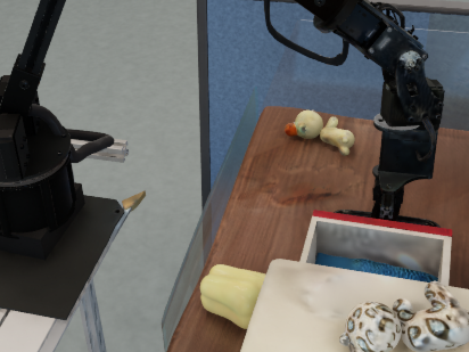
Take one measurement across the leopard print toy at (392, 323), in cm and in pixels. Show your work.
Physical size ≈ 8.5 cm
Opposite edges: (342, 333), (467, 310)
Size in pixels = sqrt((467 - 342)^2 + (333 - 310)^2) = 127 px
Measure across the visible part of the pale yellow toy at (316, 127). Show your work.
Physical size ≈ 7.1 cm
Opposite edges: (295, 120), (353, 141)
Size in pixels = sqrt((353 - 295)^2 + (141 - 120)^2) = 62 px
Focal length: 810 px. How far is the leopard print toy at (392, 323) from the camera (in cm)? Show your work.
Depth = focal length * physical size / size in pixels = 810 * 8.5 / 127 = 54.2 cm
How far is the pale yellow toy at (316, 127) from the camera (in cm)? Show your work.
Depth = focal length * physical size / size in pixels = 810 * 7.1 / 62 = 92.8 cm
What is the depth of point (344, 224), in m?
0.68
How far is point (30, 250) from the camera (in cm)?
77.0
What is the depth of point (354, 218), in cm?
68.8
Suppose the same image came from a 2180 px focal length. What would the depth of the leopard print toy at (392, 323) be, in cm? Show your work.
Depth = focal length * physical size / size in pixels = 2180 * 8.5 / 127 = 145.9 cm
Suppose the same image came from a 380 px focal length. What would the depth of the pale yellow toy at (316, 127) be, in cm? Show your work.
Depth = focal length * physical size / size in pixels = 380 * 7.1 / 62 = 43.5 cm
